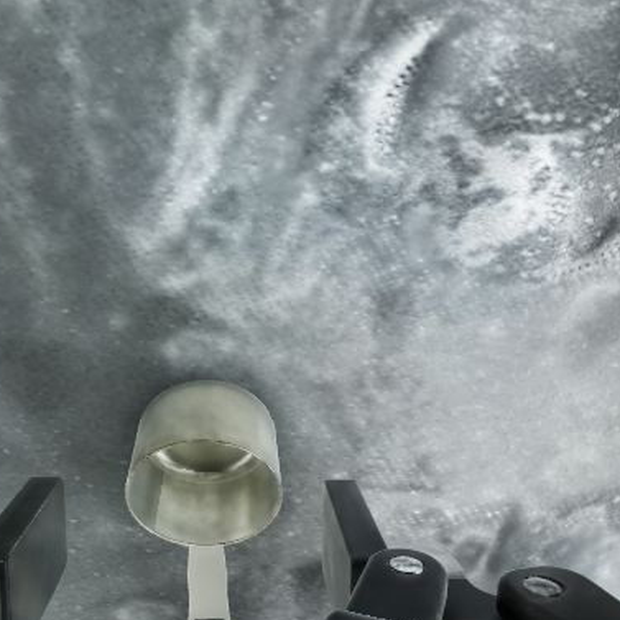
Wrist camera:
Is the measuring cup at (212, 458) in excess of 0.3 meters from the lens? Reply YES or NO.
NO
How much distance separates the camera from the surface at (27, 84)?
~0.163 meters
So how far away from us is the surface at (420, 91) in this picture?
~0.175 meters
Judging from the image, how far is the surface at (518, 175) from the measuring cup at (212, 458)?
~0.119 meters
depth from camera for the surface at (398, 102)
~0.175 meters
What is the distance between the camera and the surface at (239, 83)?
~0.169 meters
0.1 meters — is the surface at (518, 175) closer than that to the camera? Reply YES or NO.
NO
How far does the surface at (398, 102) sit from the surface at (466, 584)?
~0.119 meters
